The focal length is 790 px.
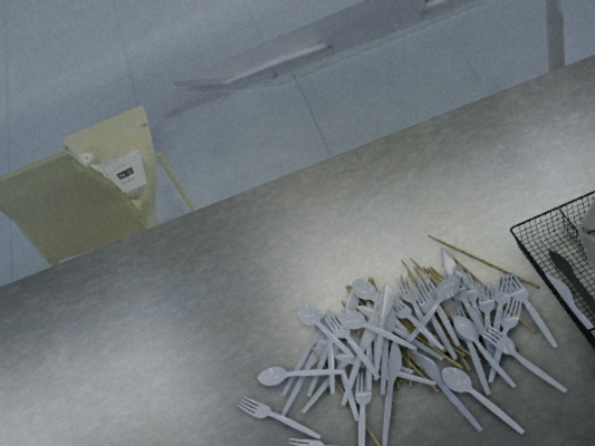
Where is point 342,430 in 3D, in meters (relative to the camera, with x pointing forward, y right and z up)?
(1.222, 0.069, -0.323)

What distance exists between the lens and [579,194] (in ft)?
4.582

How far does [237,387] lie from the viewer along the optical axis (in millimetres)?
1324

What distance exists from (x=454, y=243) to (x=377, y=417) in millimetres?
355

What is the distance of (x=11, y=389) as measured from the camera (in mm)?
1452

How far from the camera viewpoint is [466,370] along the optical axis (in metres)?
1.233

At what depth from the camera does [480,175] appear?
148.7 centimetres

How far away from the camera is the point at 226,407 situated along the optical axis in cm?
130.4

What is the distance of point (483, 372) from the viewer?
1.213 m

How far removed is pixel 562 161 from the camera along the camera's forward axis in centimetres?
145.7

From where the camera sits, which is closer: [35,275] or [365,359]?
[365,359]

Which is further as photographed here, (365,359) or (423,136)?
(423,136)

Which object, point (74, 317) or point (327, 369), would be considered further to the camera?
point (74, 317)

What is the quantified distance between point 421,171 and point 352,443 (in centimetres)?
57.1

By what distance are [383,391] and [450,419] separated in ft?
0.356

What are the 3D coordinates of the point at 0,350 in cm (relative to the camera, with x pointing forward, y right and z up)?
(152.4, -58.1, -25.0)

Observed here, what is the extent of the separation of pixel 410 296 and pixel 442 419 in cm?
23.3

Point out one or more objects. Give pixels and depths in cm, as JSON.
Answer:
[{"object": "white plastic spoon", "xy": [449, 378], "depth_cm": 122.8}, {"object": "white fork", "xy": [483, 307], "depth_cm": 129.2}, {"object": "black wire cutlery basket", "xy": [560, 264], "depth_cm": 130.7}]
